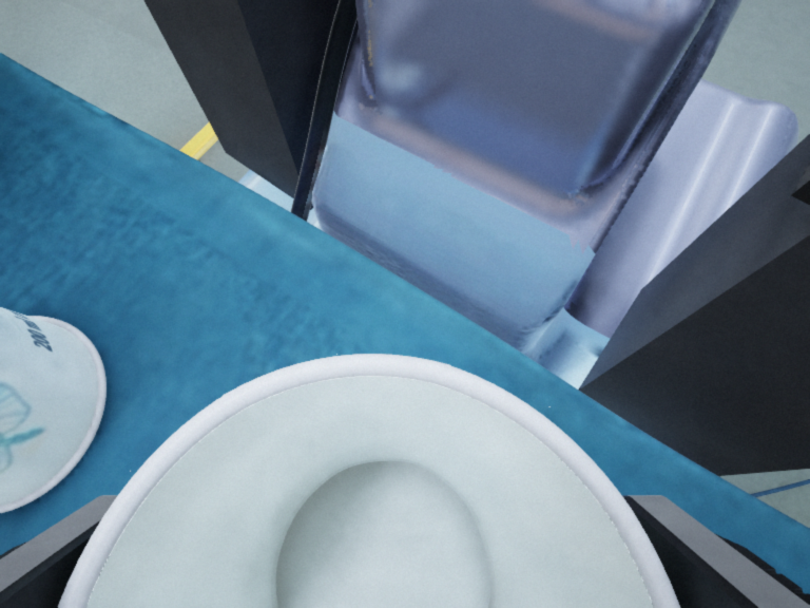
How much more forward travel do the fingers need to be level with the spot at column 485, row 570 in cm? Reply in plain English. Projected onto the approach axis, the distance from the fingertips to the spot at column 485, row 570 comes to 4.7cm.
how much distance between gripper fingers and the spot at column 243, row 340
[cm] Reply in plain English. The distance from the fingertips to the spot at column 243, row 340 is 13.5cm.
Along the hand's own axes, what displacement gets it to the spot at column 38, row 280 in cm? Reply in plain English. In the end effector's own frame, reaching the spot at column 38, row 280 takes a move of 14.6cm to the left, 4.7cm up and 12.9cm forward.
What planar nudge makes the fingers point straight at the spot at column 485, row 570 in cm? Reply in plain English. To face the spot at column 485, row 570 head-on, the hand should translate 2.3cm to the right and 2.7cm down.
